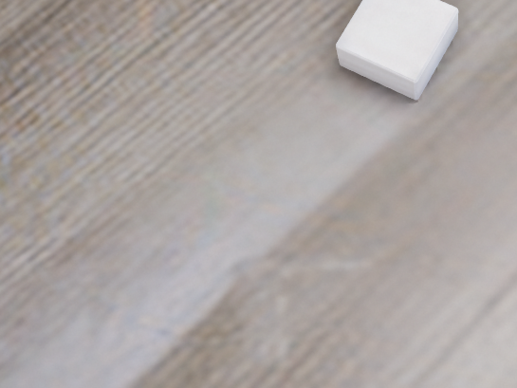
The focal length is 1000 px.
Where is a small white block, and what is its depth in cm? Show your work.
Location: (391, 19)
Edge pixels: (353, 14), (441, 58)
Apparent span = √((441 - 353)² + (58 - 14)²) = 98 px
Physical span ≈ 3.2 cm
Distance from the camera = focal length × physical span / apparent span = 1000 × 3.2 / 98 = 32.7 cm
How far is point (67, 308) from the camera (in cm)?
31.4
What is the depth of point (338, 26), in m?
0.340
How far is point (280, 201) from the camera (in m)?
0.320
